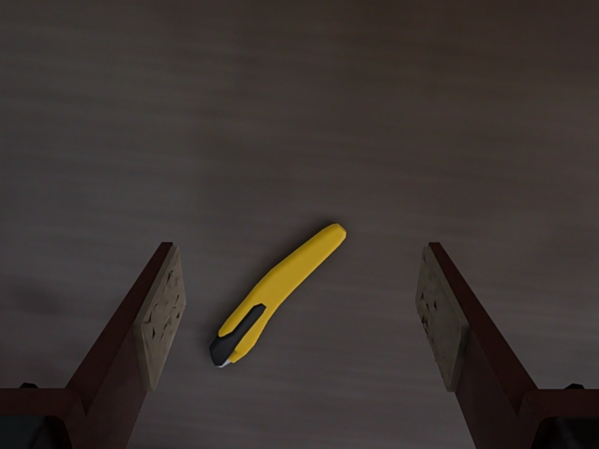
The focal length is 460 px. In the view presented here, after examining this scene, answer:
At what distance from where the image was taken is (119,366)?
0.337ft

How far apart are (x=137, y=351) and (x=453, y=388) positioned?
80 mm

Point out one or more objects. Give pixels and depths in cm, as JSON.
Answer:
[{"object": "yellow utility knife", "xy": [249, 310], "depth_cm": 24.1}]

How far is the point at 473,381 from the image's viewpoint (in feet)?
0.354

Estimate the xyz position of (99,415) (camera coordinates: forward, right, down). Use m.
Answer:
(0.092, -0.040, 0.038)

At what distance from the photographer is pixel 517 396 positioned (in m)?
0.090

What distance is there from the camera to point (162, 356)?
5.01 inches

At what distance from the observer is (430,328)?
13.6cm

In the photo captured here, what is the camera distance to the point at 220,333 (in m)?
0.247

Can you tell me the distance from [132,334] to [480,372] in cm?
8.1

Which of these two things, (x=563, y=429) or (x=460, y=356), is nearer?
(x=563, y=429)

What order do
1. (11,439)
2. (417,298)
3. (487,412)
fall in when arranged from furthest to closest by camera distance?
(417,298) → (487,412) → (11,439)

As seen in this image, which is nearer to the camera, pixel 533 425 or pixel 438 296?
pixel 533 425

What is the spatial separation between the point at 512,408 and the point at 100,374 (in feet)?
0.268

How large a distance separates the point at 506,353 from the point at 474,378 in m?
0.011

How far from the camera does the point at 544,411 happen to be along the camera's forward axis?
7.9cm

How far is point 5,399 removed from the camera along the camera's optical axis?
8.1 centimetres

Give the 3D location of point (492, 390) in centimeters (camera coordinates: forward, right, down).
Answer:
(9.7, 4.0, 3.5)
